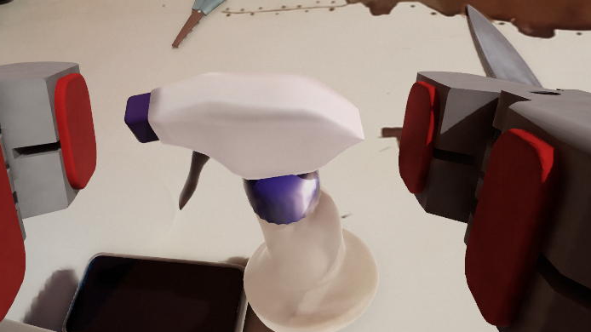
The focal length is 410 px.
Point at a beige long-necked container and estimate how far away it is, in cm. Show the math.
Location: (284, 293)
Endpoints: (245, 294), (364, 243)
Span in pixels = √((364 - 245)² + (294 - 243)²) = 129 px
Physical span ≈ 8.3 cm
Distance = focal length · physical span / span in pixels = 410 · 8.3 / 129 = 26.4 cm
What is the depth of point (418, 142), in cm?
11.7
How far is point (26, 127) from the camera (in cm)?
9.8
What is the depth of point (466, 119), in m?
0.101
